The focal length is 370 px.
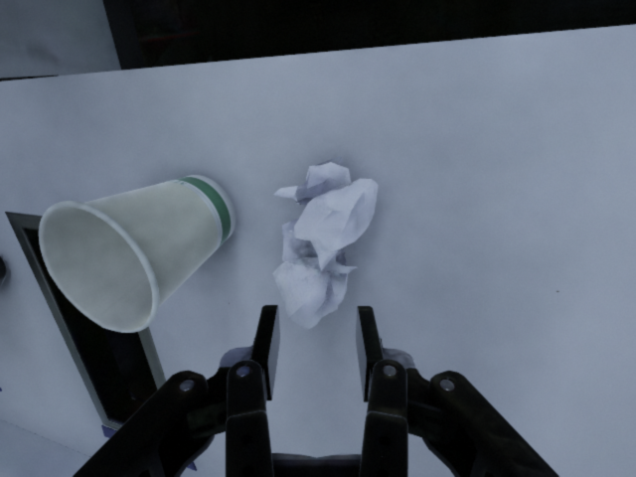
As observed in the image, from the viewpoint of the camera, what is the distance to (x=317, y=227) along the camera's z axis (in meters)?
0.209

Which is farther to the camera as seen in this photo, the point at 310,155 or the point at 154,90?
the point at 154,90

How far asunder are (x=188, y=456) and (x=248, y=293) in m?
0.209

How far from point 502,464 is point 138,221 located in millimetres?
202

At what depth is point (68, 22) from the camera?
1003mm

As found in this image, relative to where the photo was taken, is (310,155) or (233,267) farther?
(233,267)

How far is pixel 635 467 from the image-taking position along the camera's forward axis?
0.266 metres

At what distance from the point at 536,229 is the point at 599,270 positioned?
44 millimetres

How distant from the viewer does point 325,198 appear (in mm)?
207

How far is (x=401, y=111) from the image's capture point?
8.63 inches

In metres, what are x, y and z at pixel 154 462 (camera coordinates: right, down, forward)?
(-0.048, 0.066, 0.108)

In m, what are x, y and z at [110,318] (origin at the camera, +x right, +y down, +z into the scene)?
(-0.138, 0.053, 0.244)

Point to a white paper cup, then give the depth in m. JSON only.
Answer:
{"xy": [97, 245], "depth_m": 0.259}

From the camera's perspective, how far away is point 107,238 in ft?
0.870

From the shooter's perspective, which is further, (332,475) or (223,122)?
(223,122)

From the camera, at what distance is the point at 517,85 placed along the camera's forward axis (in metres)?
0.194

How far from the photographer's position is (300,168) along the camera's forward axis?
0.259 metres

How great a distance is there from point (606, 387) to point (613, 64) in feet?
0.671
